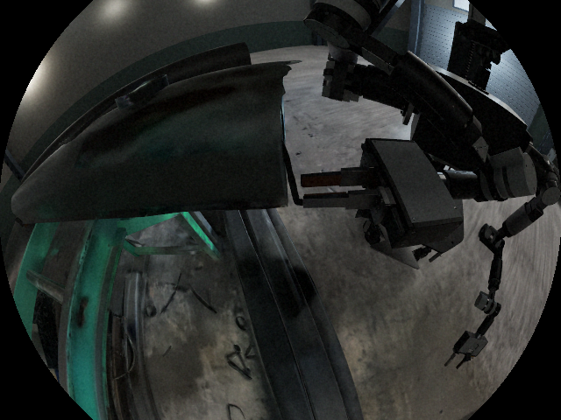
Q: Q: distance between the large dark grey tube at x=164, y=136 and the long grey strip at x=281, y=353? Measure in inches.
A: Around 27.9in.
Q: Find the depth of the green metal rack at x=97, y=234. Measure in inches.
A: Around 11.4in.
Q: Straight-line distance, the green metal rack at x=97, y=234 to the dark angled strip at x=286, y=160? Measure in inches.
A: Around 17.1in.
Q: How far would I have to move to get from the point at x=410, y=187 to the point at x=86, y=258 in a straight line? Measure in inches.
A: Around 21.9in.
